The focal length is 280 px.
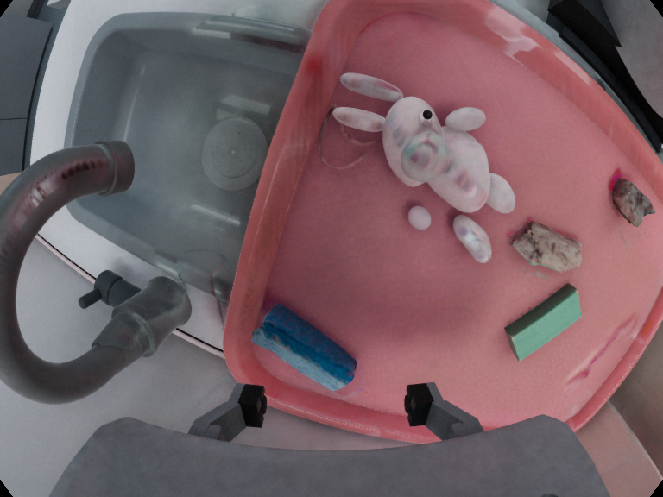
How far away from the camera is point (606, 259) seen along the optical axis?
143 mm

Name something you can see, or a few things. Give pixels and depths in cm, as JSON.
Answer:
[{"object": "blue block", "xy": [301, 352], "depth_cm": 16.0}, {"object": "plush bunny", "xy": [402, 137], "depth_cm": 10.8}, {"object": "green block", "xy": [567, 298], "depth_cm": 14.2}, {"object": "rock", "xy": [637, 208], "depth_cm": 10.8}, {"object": "knob", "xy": [105, 282], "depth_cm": 15.8}]

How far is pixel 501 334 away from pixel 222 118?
0.900ft

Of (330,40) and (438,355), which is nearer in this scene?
(330,40)

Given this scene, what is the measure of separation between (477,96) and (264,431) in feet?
0.828

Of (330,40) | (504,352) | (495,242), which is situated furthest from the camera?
(504,352)

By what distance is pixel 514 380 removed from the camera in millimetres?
182

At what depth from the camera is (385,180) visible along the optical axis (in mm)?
144

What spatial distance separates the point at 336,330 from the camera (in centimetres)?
17.6

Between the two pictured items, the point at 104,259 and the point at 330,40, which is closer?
the point at 330,40

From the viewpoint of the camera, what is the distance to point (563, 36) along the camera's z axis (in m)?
0.096

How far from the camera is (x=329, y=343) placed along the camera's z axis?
17.2cm

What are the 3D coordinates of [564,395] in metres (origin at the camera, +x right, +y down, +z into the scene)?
(0.242, 0.153, 0.188)

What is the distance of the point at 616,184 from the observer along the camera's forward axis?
0.403ft

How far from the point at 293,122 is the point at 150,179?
0.597 feet

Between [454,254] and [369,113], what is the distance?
0.093 meters

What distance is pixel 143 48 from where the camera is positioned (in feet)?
0.535

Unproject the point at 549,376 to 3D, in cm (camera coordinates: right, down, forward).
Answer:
(19.9, 11.7, 18.0)
